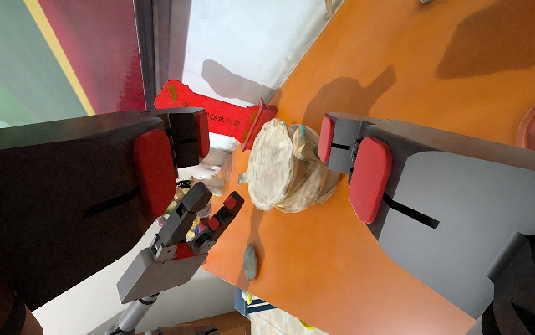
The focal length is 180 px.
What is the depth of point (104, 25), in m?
0.34
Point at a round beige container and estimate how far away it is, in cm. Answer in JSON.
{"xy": [292, 153], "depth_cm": 24.9}
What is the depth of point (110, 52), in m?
0.38
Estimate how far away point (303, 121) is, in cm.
42.2
